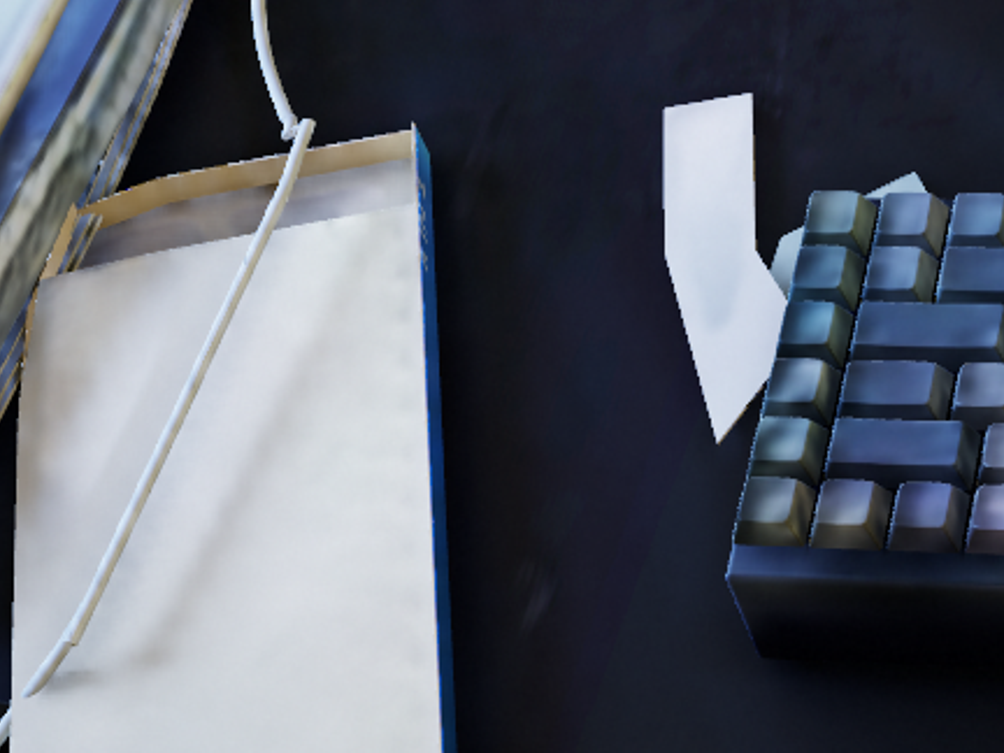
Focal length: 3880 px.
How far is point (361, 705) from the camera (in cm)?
96.6
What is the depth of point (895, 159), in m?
1.038
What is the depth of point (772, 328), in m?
1.012
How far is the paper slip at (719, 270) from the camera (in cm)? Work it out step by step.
True span ≈ 2.5 cm
Edges: (671, 278), (764, 263)
Span in pixels = √((764 - 671)² + (278 - 263)²) = 94 px
Depth = focal length × true span / span in pixels = 3880 × 2.5 / 94 = 103.2 cm
